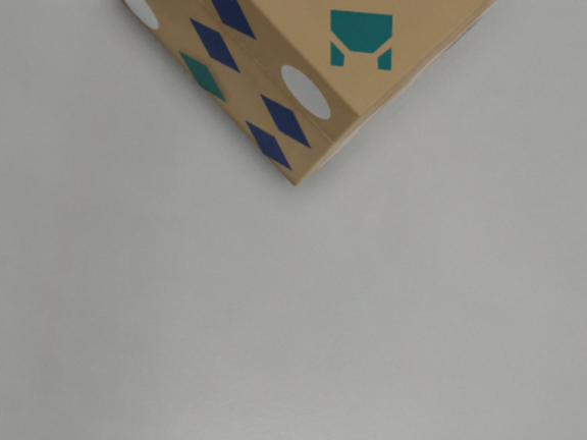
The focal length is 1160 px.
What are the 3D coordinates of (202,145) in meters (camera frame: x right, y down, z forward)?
(-0.019, -0.016, 0.241)

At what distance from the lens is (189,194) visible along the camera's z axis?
0.782 feet

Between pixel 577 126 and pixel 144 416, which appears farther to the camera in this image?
pixel 577 126

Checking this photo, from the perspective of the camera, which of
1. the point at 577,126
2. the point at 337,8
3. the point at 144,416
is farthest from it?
the point at 577,126

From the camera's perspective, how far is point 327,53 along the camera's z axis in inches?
7.37

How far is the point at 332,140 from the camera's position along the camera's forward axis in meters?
0.204

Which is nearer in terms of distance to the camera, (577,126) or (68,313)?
(68,313)

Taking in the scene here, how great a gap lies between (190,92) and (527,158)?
75mm

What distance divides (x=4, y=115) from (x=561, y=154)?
119 mm

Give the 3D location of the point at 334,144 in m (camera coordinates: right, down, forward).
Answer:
(0.007, -0.013, 0.206)

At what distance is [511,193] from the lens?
25.2cm

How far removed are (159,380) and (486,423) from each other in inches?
2.71

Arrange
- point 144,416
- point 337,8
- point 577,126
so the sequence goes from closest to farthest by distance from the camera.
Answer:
point 337,8, point 144,416, point 577,126

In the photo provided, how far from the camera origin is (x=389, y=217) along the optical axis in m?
0.246

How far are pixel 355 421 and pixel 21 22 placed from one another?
0.349ft

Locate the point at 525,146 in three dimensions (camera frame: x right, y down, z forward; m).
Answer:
(0.051, -0.016, 0.254)

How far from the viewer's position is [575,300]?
0.821 feet

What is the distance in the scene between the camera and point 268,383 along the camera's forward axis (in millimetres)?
235

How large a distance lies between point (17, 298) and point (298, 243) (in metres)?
0.057

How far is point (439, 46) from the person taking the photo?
194mm

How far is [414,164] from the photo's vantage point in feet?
0.816

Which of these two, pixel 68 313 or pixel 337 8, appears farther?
pixel 68 313
